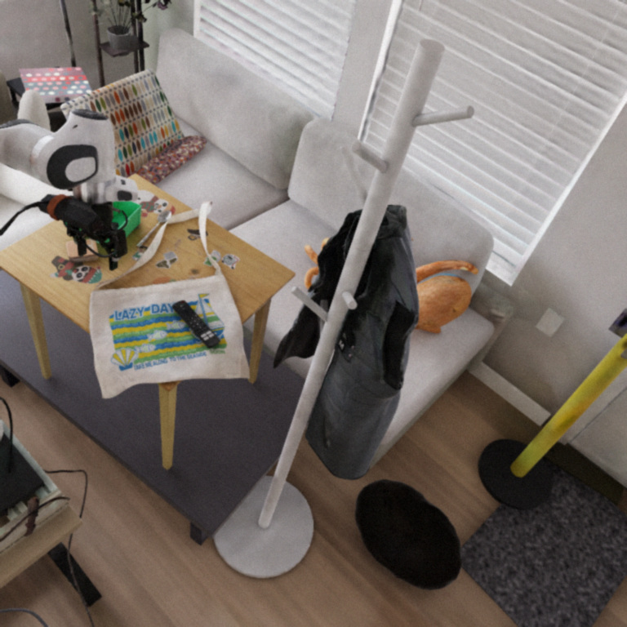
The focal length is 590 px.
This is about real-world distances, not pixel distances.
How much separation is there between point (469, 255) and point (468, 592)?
120.0 cm

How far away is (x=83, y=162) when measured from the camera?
1.12m

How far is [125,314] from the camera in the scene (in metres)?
1.43

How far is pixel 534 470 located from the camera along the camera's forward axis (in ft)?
7.87

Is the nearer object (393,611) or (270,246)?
(393,611)

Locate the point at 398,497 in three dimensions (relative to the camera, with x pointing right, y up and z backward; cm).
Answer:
(30.0, -64.7, -207.9)

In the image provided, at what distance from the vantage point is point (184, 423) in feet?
6.10

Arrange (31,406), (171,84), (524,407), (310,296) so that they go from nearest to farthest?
1. (310,296)
2. (31,406)
3. (524,407)
4. (171,84)

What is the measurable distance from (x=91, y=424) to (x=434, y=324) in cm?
116.2

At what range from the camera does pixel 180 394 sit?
192.1cm

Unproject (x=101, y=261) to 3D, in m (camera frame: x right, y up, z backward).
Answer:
(-0.549, 0.134, -1.534)

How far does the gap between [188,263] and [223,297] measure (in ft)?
0.52

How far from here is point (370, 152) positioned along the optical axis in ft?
2.96

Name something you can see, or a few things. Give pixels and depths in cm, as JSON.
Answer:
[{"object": "waistcoat", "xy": [343, 430], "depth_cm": 142.2}, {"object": "coat stand", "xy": [277, 516], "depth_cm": 212.8}, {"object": "white tote bag", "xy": [128, 317], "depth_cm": 143.0}, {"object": "dark remote", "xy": [199, 324], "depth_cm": 143.2}, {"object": "orange plush octopus", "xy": [438, 295], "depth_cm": 199.5}, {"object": "speckled bolster cushion", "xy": [166, 160], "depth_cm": 258.1}]

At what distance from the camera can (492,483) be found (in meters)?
2.35

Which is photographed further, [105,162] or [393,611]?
[393,611]

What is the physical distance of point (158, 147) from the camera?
2.64 m

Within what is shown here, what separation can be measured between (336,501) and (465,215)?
1.17 m
